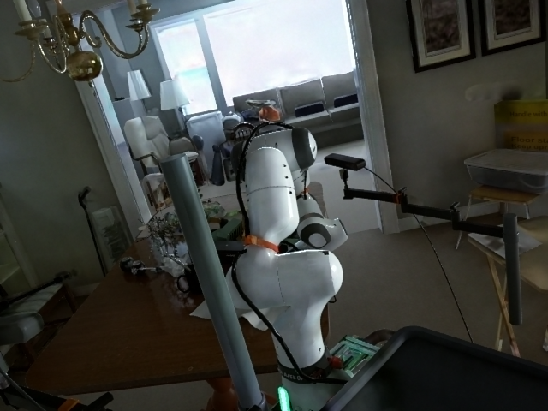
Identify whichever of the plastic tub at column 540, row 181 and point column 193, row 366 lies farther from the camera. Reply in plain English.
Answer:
The plastic tub at column 540, row 181 is the farther one.
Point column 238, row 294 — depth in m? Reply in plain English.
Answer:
The camera is 0.94 metres from point column 238, row 294.
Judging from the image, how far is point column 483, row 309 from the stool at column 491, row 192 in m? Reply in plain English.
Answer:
Close to 0.82 metres.
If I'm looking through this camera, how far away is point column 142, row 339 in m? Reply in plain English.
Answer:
Its depth is about 1.51 metres.
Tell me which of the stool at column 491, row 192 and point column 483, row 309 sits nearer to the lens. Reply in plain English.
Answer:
Point column 483, row 309.
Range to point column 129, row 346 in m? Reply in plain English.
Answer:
Its depth is about 1.49 metres.
